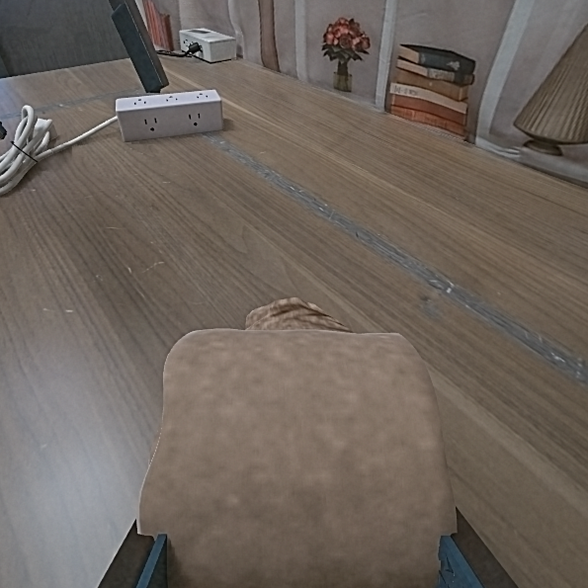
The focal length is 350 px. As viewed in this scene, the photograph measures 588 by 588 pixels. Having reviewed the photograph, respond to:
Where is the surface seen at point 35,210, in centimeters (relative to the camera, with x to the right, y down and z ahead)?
(-27.0, -9.0, 33.5)

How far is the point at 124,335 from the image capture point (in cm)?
25.9

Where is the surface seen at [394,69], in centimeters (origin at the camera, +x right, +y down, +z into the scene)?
(15.3, -35.0, 48.3)

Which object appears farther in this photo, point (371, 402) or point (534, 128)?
point (534, 128)

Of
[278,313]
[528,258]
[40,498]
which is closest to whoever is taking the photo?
[278,313]

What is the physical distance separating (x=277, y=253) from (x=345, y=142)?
243mm

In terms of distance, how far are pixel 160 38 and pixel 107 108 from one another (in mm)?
539

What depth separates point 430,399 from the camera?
0.104 meters

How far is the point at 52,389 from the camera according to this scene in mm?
233

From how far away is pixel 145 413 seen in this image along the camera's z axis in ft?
0.753

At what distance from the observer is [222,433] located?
9.7 centimetres

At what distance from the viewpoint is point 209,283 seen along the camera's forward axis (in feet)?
0.963

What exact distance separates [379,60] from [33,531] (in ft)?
2.035

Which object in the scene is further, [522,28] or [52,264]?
[522,28]

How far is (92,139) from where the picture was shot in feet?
1.424

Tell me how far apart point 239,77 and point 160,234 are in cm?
48.6

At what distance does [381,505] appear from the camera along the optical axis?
3.86 inches
